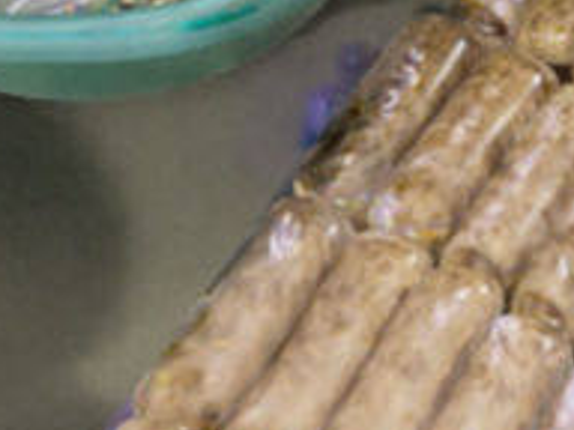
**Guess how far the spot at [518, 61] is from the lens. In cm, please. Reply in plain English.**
Roughly 92.6 cm from the viewpoint.

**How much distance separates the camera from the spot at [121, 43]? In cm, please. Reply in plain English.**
The camera is 83.9 cm from the spot at [121, 43].

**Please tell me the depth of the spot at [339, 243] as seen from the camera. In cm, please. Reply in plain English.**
Estimated at 88.5 cm.

